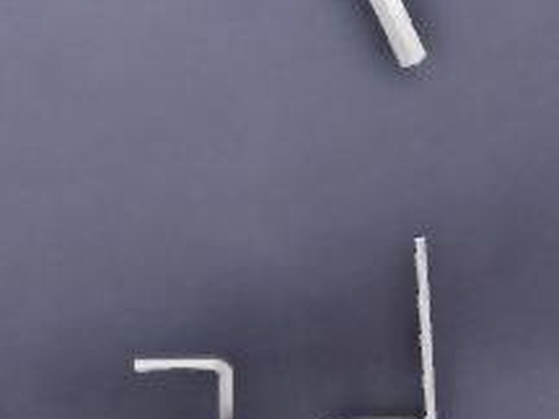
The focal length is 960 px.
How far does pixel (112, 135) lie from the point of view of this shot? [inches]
7.3 inches.
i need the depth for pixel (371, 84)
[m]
0.183 metres.
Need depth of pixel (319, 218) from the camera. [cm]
19.7 centimetres.
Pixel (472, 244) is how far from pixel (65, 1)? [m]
0.095 metres.
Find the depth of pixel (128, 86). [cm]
18.1 centimetres.
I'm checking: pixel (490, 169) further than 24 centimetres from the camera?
Nope.
